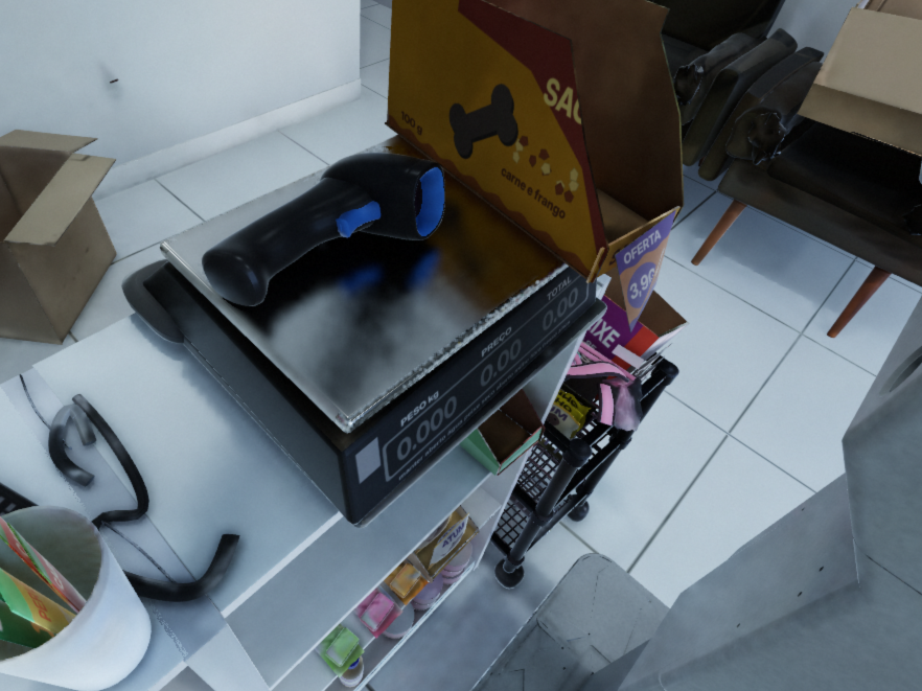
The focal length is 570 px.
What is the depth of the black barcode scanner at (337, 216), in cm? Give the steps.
Physical span ≈ 18.8 cm
Edges: (202, 269), (444, 175)
Span in pixels = √((444 - 202)² + (269 - 175)²) = 260 px
Distance = focal length · physical span / span in pixels = 570 · 18.8 / 260 = 41.2 cm
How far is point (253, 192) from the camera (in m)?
2.117
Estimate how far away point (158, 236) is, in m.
1.920
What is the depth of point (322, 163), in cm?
227.7
